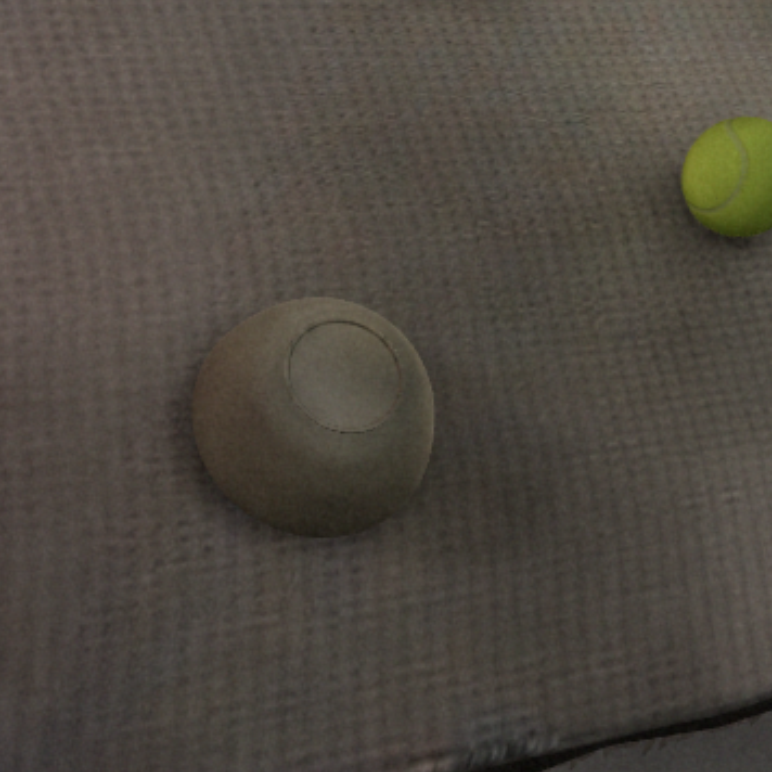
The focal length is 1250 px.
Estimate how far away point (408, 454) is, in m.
0.567
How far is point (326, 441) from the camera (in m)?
0.543
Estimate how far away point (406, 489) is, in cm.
58.6
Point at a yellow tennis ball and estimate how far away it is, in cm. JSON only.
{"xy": [749, 170], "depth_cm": 66.5}
